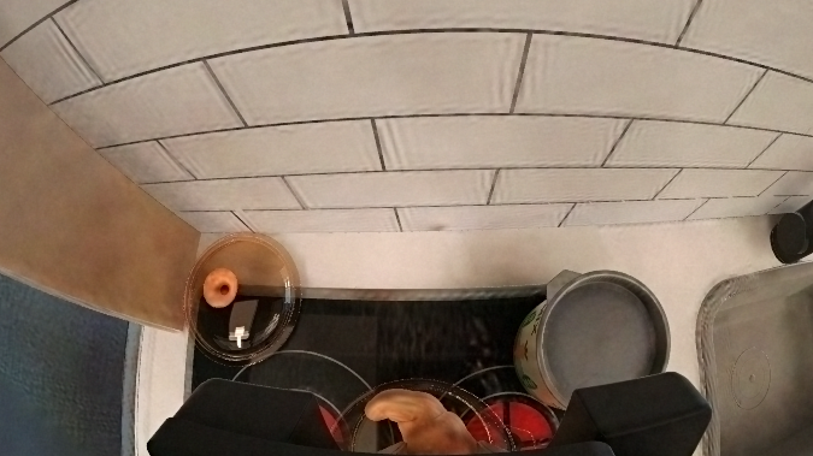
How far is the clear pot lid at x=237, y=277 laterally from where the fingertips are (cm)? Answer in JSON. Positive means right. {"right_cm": -11.8}
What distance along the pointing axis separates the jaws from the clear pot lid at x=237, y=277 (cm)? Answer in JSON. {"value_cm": 7.0}
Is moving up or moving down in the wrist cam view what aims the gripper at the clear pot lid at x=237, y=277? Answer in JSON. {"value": "up"}
